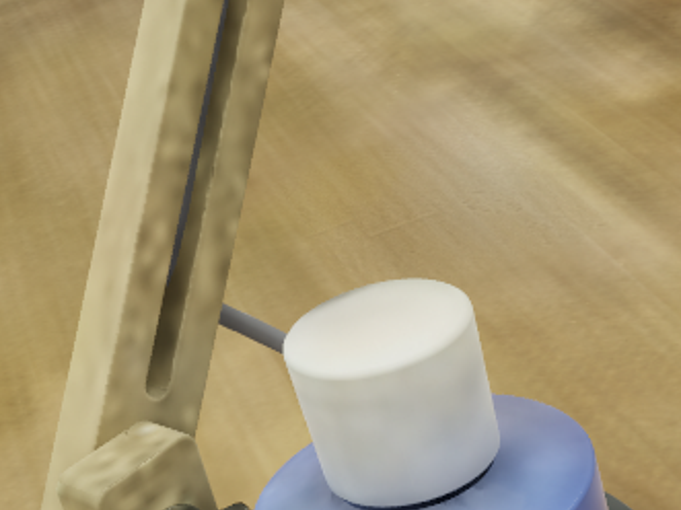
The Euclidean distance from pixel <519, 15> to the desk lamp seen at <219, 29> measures 462 millimeters.
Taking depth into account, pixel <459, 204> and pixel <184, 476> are 310 millimeters apart.
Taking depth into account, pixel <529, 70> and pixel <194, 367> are 407 millimeters apart.
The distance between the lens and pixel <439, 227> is 708 millimeters.
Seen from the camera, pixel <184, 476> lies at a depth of 428 millimeters.
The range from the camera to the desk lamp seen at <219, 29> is 446 millimeters.
